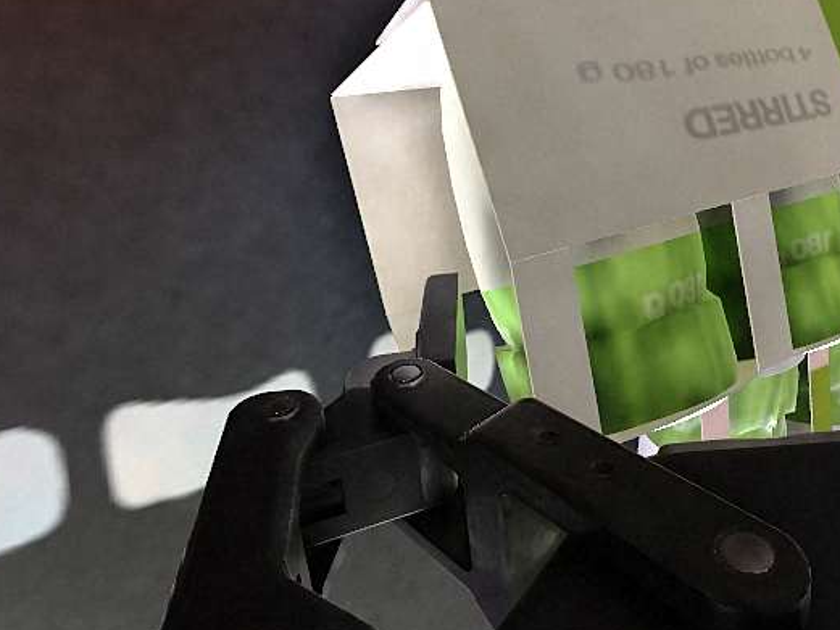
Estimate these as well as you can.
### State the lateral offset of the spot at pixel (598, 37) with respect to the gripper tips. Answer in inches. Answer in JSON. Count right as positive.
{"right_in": -0.5}

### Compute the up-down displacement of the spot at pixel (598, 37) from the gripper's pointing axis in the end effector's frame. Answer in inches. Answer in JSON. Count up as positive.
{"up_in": 2.0}

